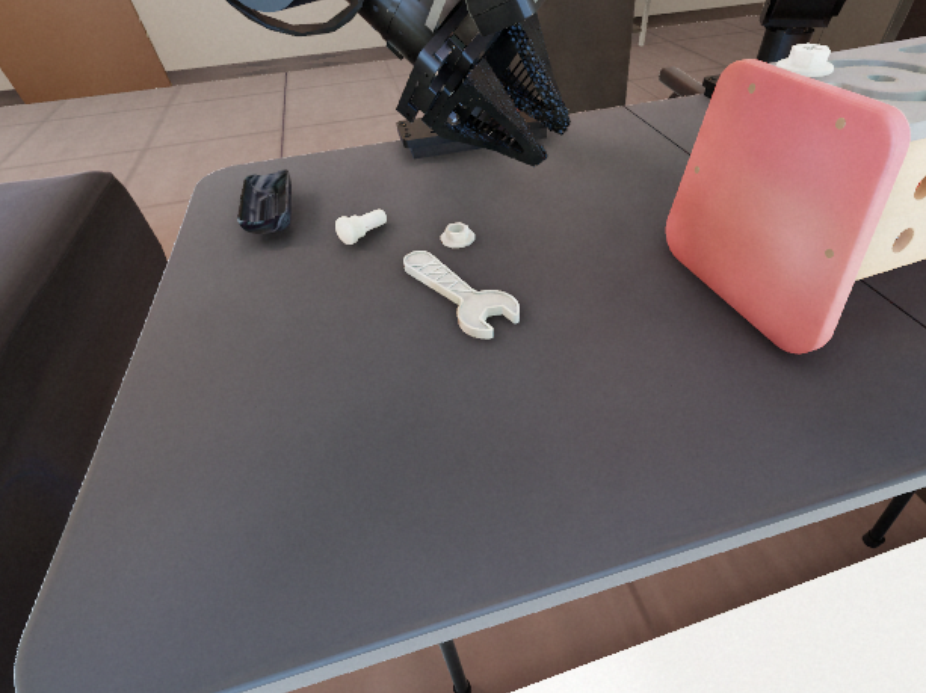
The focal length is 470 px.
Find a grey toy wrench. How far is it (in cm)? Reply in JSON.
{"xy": [429, 272], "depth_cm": 41.6}
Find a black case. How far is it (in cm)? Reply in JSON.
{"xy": [274, 207], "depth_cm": 51.9}
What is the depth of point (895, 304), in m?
0.380
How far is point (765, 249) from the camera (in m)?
0.335
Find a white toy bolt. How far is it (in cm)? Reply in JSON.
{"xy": [355, 227], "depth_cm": 45.2}
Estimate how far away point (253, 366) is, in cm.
35.6
